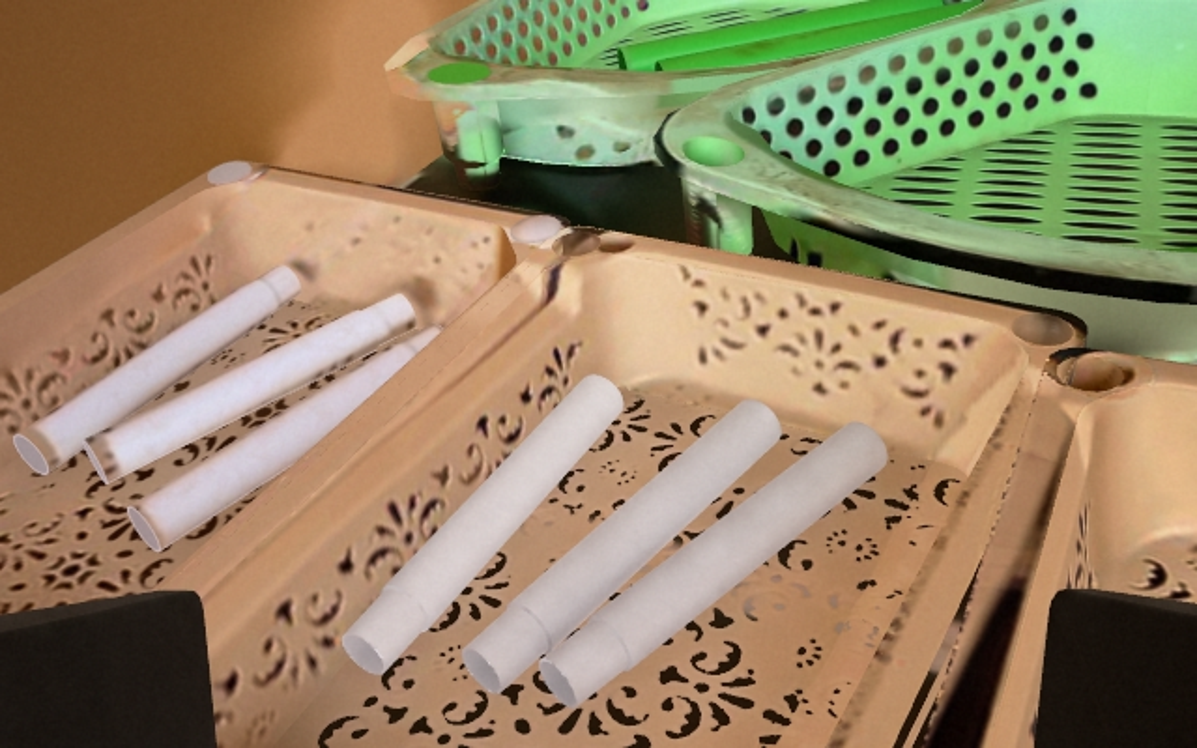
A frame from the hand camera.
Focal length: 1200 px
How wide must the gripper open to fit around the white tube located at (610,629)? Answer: 0.02 metres
